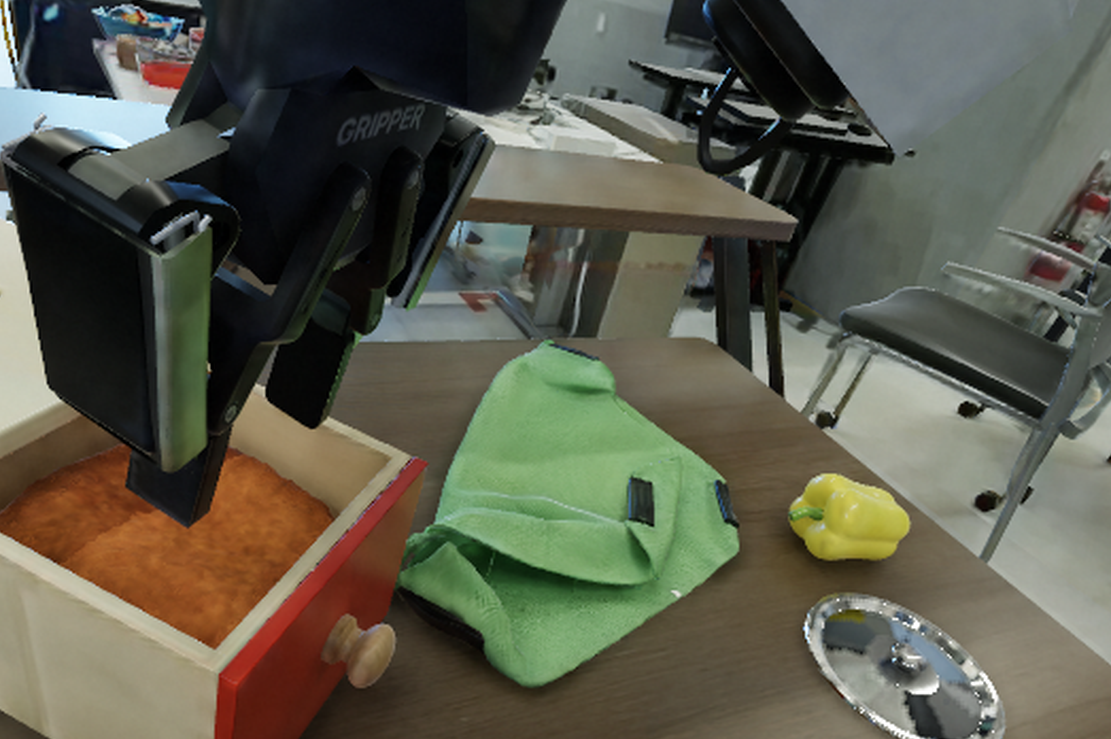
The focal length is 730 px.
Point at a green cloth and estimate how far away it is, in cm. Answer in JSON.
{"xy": [515, 574], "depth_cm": 36.9}
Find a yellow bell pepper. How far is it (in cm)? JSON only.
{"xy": [835, 502], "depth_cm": 41.4}
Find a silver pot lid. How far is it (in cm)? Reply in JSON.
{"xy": [855, 638], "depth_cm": 37.9}
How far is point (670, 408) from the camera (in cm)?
54.9
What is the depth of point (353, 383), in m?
0.487
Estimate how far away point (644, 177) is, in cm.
59.4
